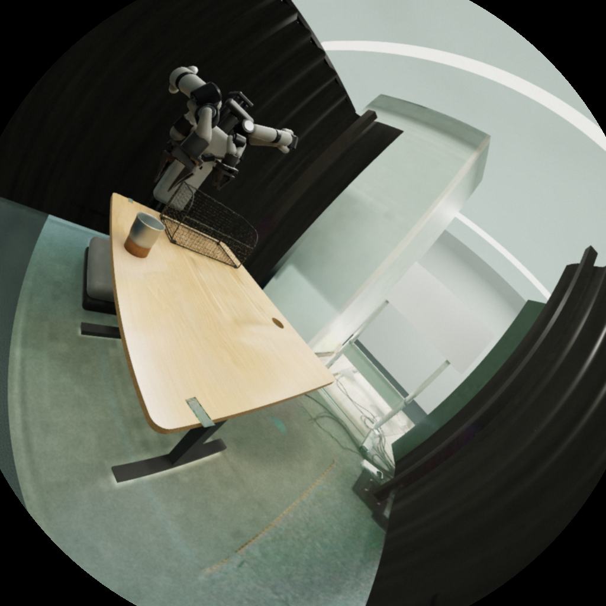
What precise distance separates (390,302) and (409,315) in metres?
0.189

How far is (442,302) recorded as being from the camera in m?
1.575

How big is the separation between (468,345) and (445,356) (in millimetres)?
202

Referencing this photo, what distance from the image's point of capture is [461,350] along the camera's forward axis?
4.749 ft

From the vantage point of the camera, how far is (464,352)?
143.6 centimetres

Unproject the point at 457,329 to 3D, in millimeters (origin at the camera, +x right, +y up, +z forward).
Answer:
(1132, -193, 1491)

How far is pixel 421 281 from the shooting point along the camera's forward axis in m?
1.674

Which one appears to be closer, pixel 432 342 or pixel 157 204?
pixel 157 204

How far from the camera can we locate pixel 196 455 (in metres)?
0.700

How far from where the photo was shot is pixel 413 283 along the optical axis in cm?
170.2

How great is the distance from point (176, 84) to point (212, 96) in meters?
0.192

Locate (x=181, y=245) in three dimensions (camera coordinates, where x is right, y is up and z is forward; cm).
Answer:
(-38.5, 18.3, 67.2)

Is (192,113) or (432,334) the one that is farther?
(432,334)

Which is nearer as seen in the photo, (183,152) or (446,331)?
(183,152)

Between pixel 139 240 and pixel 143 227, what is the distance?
1.25 inches

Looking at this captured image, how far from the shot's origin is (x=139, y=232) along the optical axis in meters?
0.417

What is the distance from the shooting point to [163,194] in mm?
842
